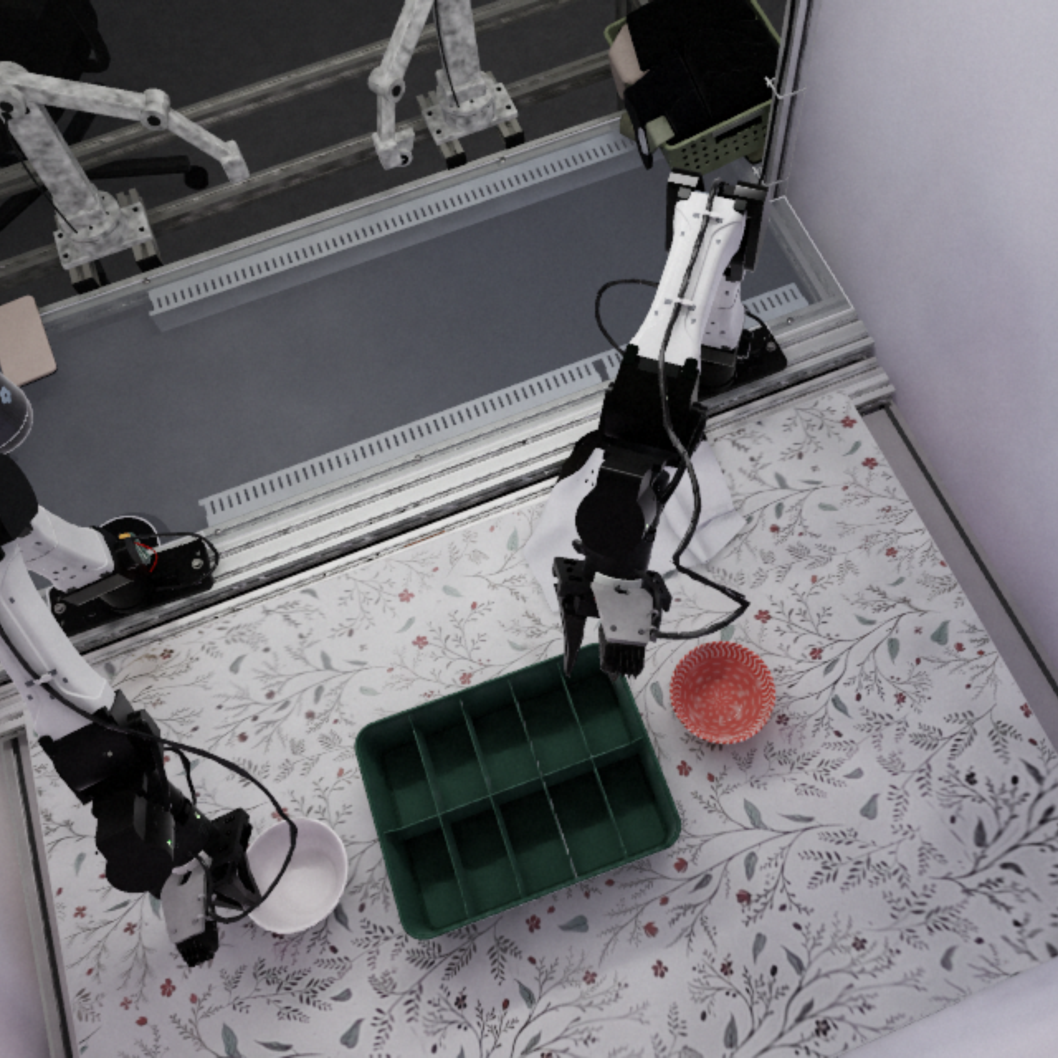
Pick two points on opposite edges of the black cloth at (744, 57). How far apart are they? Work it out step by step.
True size ≈ 11.7 cm
Edge pixels: (694, 80), (774, 44)
Size in pixels = √((774 − 694)² + (80 − 44)²) = 88 px
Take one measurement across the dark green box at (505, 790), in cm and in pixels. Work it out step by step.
True size ≈ 31.1 cm
Edge pixels: (378, 839), (649, 737)
Size in pixels = √((649 − 378)² + (839 − 737)²) = 290 px
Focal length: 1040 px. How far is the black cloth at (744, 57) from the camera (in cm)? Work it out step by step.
Depth = focal length × true size ÷ size in pixels = 1040 × 11.7 ÷ 88 = 138.3 cm
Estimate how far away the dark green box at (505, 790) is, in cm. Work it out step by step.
Depth = focal length × true size ÷ size in pixels = 1040 × 31.1 ÷ 290 = 111.5 cm
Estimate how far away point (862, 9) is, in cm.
113.7
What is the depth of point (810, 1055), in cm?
106.9
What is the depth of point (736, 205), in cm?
93.2
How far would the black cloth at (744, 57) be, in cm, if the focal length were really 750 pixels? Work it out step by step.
Depth = focal length × true size ÷ size in pixels = 750 × 11.7 ÷ 88 = 99.7 cm
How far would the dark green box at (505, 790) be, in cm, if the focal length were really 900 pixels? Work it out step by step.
Depth = focal length × true size ÷ size in pixels = 900 × 31.1 ÷ 290 = 96.5 cm
